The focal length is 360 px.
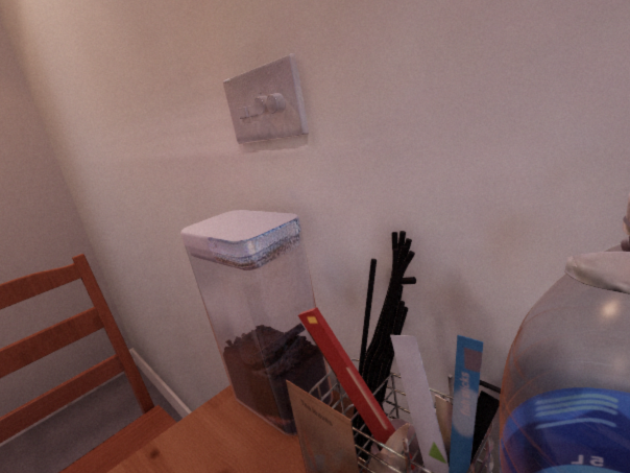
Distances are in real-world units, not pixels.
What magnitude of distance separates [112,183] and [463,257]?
1.134 meters

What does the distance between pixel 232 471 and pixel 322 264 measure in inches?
11.40

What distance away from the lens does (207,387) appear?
1.173m

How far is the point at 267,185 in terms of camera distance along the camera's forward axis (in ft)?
1.743

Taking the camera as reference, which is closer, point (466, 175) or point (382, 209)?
point (466, 175)

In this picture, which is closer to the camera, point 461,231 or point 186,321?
point 461,231

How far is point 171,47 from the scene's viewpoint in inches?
23.27

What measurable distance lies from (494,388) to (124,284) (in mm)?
1625

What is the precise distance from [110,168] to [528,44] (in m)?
1.152

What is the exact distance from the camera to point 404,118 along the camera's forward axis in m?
0.337

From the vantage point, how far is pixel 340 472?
1.149 ft

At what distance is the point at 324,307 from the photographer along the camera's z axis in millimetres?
535

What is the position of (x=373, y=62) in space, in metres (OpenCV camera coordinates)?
(0.055, -0.163, 0.339)

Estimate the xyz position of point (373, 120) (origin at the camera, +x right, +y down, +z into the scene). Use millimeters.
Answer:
(59, -115, 361)

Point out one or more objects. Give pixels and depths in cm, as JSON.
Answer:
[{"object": "long narrow red packet", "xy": [324, 335], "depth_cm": 34.9}, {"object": "chair", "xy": [100, 466], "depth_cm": 87.9}, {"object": "white stick sachet", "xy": [429, 436], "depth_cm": 31.1}, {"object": "brown paper packet", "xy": [319, 431], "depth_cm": 35.6}]

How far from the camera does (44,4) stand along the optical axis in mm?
1003

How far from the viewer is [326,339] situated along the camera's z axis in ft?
1.145

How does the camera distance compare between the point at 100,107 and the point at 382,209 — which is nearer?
the point at 382,209
